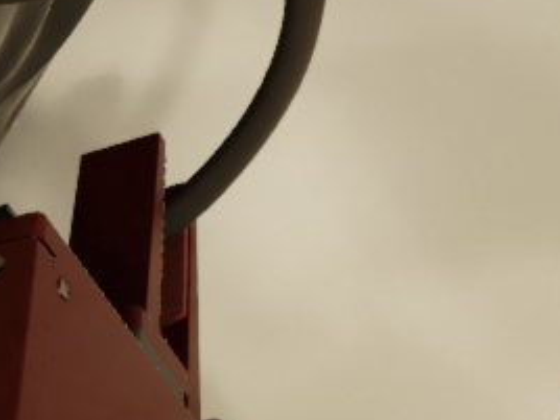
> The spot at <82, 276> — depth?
24.5 cm.
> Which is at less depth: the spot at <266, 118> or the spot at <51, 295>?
The spot at <51, 295>.
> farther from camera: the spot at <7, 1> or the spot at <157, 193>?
The spot at <157, 193>.
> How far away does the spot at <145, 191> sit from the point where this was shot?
33.1 cm.
